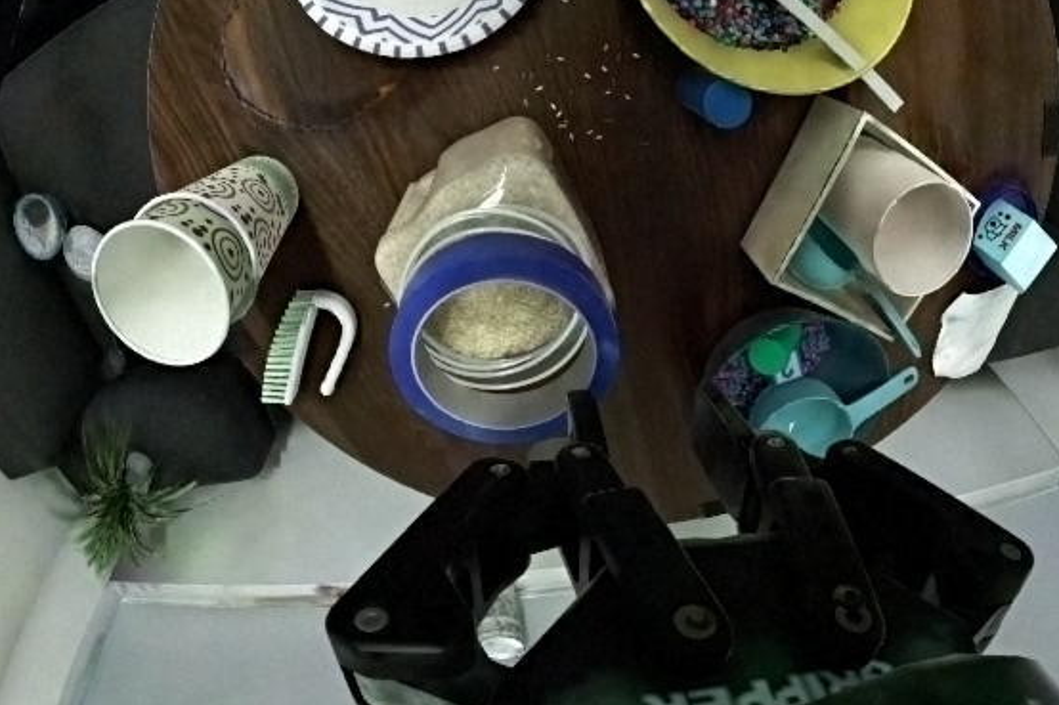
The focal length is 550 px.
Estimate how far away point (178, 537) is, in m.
1.230
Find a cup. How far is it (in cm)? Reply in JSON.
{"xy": [262, 205], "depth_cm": 28.1}
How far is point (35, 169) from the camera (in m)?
0.879
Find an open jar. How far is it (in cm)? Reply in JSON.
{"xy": [526, 201], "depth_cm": 23.1}
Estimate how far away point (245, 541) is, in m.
1.188
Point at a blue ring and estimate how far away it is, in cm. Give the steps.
Position in the image: (582, 291)
Edges: (390, 338), (616, 338)
Apparent span = 616 - 390 = 226 px
Physical span ≈ 9.4 cm
Depth = focal length × physical span / apparent span = 550 × 9.4 / 226 = 22.9 cm
